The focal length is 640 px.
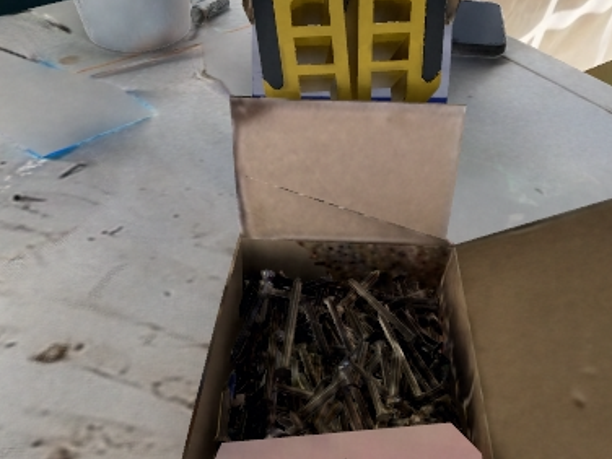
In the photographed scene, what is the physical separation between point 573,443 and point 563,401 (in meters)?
0.01

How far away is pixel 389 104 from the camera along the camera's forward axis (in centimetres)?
18.7

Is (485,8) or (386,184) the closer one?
(386,184)

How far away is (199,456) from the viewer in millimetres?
178

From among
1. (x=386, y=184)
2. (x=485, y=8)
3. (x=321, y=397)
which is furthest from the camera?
(x=485, y=8)

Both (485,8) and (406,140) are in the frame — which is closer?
(406,140)

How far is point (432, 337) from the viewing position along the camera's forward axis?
20.9 cm

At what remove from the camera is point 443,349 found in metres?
0.21

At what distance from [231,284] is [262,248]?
0.02 meters

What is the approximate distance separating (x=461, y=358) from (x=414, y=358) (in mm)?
15

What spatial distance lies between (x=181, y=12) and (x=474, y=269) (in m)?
0.32

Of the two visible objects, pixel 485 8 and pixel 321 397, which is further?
pixel 485 8

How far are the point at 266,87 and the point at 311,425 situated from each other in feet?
0.32

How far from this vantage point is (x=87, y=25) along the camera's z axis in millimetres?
447

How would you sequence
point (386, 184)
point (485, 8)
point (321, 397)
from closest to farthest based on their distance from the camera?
point (321, 397)
point (386, 184)
point (485, 8)

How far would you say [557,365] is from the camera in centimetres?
16.7

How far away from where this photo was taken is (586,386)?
160mm

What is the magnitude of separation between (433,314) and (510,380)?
4.5 centimetres

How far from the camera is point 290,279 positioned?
0.23m

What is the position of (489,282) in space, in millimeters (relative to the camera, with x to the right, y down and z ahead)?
(57, 17, 196)

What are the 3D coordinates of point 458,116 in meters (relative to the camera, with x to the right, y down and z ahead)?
(0.045, -0.033, 0.186)

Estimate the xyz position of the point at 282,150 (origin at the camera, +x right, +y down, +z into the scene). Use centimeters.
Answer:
(-0.7, -2.4, 20.1)

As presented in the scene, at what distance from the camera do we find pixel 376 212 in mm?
207
